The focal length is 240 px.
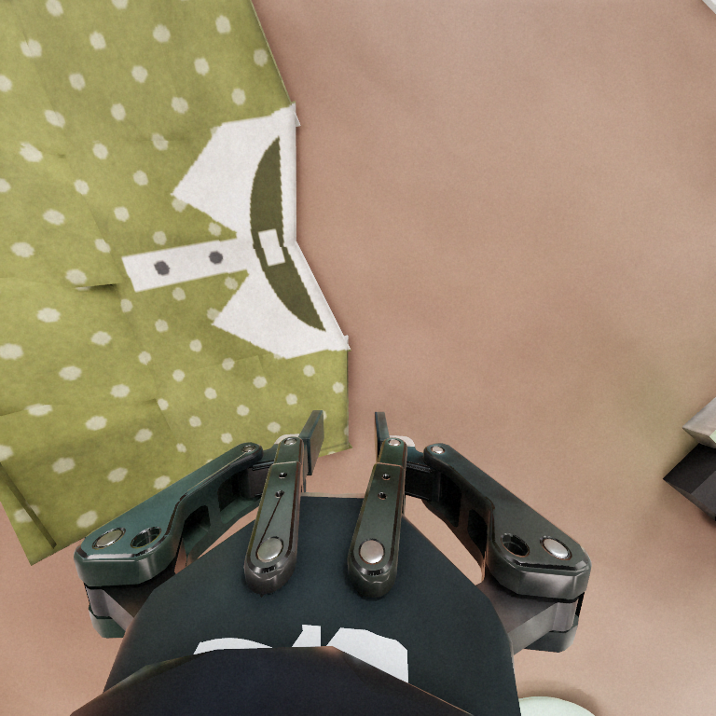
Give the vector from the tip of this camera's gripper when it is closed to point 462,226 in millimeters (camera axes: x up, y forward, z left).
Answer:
(140, 7, -81)

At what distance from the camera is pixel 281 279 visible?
0.540ft

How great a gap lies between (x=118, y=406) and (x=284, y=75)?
239 mm

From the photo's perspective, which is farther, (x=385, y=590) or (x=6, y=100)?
(x=6, y=100)

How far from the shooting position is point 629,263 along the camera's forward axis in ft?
0.580

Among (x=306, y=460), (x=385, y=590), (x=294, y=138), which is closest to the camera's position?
(x=385, y=590)

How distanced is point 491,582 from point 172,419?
0.204 m

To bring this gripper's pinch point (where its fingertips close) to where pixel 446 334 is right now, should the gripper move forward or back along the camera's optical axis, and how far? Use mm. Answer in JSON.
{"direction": "forward", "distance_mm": 21}

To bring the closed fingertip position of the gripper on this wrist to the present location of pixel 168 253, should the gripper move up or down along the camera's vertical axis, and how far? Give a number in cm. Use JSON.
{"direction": "up", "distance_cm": 11.6}

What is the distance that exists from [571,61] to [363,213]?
16.3 cm

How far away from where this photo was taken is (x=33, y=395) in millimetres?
135

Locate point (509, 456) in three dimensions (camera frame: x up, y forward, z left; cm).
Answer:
(-8.5, 20.3, -13.1)

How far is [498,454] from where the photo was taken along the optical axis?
20.2cm

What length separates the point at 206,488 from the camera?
0.285 ft

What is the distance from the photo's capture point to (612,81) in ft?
0.508

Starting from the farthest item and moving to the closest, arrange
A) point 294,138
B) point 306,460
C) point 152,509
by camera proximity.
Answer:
point 294,138
point 306,460
point 152,509

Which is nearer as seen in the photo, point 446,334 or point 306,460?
point 306,460

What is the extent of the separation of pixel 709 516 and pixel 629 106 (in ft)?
1.173

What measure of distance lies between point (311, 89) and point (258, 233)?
9.6 cm

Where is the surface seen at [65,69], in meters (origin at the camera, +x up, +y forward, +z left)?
(0.169, 0.138, 0.171)

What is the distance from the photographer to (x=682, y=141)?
0.163 meters

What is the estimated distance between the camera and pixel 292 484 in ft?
0.263

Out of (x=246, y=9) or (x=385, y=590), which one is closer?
(x=385, y=590)

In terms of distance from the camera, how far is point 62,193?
14.4 cm

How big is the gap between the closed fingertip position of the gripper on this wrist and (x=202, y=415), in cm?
10.9

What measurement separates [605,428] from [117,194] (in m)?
0.403

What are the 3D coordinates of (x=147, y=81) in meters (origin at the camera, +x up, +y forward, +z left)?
(0.166, 0.141, 0.126)
